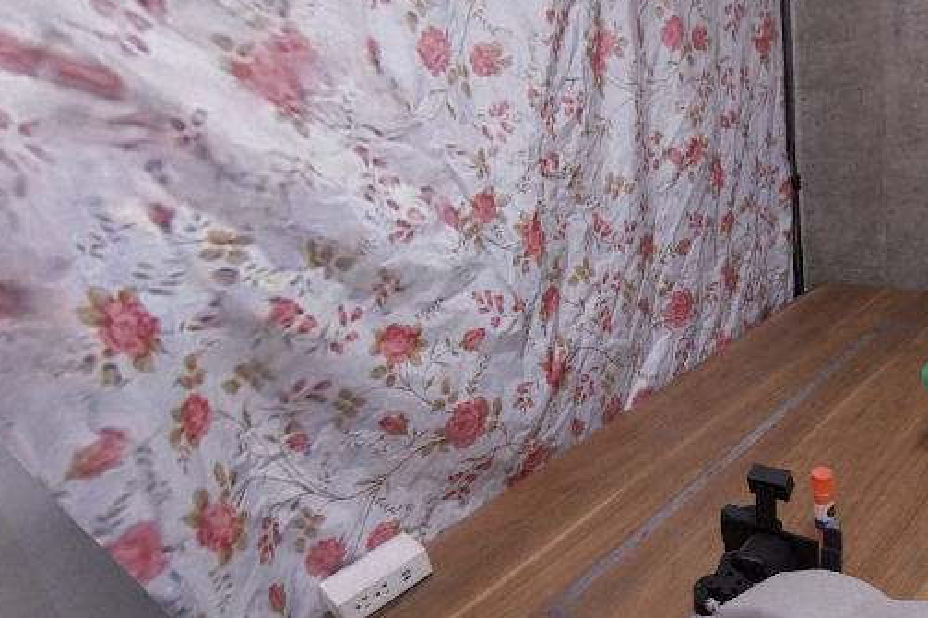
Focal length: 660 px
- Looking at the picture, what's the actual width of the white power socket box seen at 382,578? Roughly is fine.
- Around 8cm.
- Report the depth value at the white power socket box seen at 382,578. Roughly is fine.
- Around 92cm.
